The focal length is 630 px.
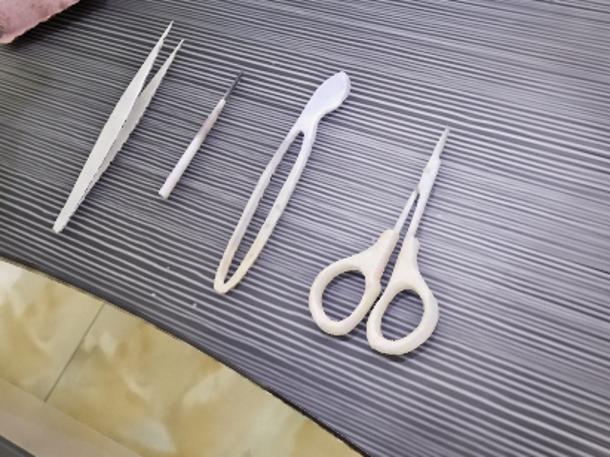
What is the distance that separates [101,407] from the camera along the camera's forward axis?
521 millimetres

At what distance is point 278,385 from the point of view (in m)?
0.230

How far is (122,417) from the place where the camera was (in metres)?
0.513

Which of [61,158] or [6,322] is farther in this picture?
[6,322]

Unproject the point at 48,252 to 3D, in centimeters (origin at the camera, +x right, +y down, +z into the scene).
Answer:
(-11.2, 1.1, 28.2)

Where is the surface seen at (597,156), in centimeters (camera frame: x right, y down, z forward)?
(11.4, -2.8, 24.2)

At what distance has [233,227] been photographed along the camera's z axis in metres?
0.266

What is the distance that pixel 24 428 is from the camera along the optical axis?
11.82 inches

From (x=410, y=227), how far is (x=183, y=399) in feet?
1.079

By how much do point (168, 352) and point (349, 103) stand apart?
0.323m

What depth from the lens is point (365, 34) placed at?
0.299 metres

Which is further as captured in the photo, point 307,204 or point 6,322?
point 6,322

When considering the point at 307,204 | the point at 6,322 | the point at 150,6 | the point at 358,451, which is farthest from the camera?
the point at 6,322

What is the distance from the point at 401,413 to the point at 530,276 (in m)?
0.068

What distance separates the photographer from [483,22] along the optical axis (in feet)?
0.937

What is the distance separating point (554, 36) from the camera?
0.896ft

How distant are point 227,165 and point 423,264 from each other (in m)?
0.099

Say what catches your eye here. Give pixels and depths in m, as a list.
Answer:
- small cream handled scissors (402, 270): 0.233 m
- silver metal tweezers (119, 135): 0.302 m
